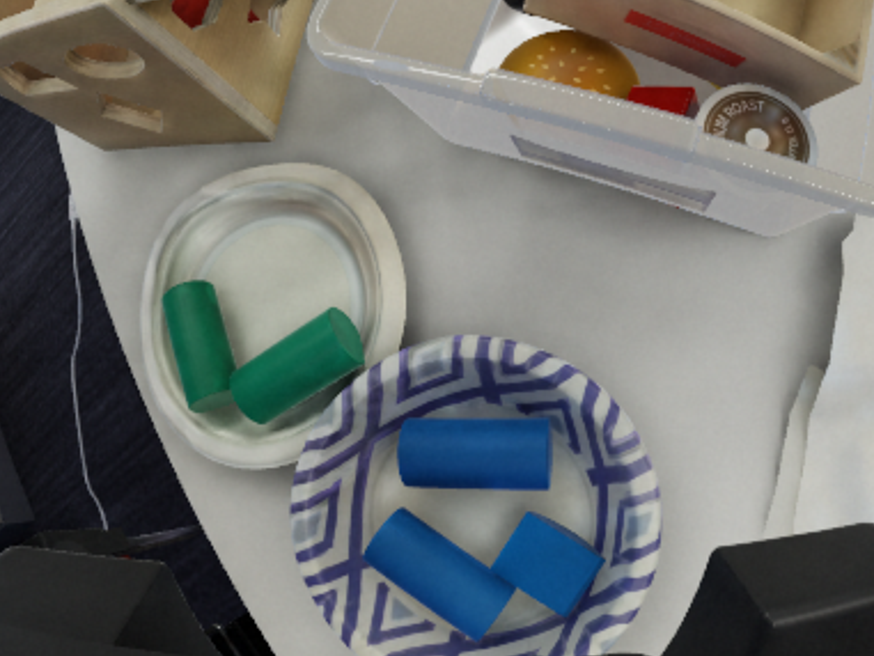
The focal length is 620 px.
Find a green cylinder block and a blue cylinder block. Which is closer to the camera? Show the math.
Green cylinder block: at (198, 308), depth ≈ 28.0 cm
Blue cylinder block: at (496, 443), depth ≈ 23.8 cm
Depths: 23.8 < 28.0
Answer: blue cylinder block
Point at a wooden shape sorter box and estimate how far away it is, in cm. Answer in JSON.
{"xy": [44, 10], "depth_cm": 18.2}
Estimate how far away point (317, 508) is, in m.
0.25
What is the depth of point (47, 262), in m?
1.28
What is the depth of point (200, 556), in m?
1.10
